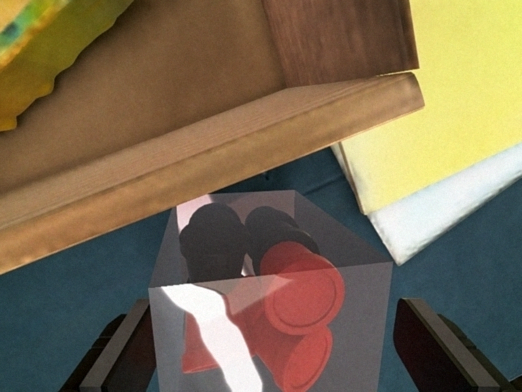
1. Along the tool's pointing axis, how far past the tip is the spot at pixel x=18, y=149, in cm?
6.0 cm
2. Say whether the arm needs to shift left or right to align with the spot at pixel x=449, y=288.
right
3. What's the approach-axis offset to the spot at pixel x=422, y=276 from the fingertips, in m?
0.117 m
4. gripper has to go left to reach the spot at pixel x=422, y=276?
no
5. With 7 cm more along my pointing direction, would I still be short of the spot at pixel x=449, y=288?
yes
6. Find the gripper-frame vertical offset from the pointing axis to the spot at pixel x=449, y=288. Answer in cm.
down by 7.1 cm
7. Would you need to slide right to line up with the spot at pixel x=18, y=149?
no
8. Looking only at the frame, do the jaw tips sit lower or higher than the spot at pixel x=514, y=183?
lower
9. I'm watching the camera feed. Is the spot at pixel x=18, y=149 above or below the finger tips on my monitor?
above
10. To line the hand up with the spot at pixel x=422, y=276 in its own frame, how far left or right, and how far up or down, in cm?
right by 12.6 cm / down by 5.6 cm
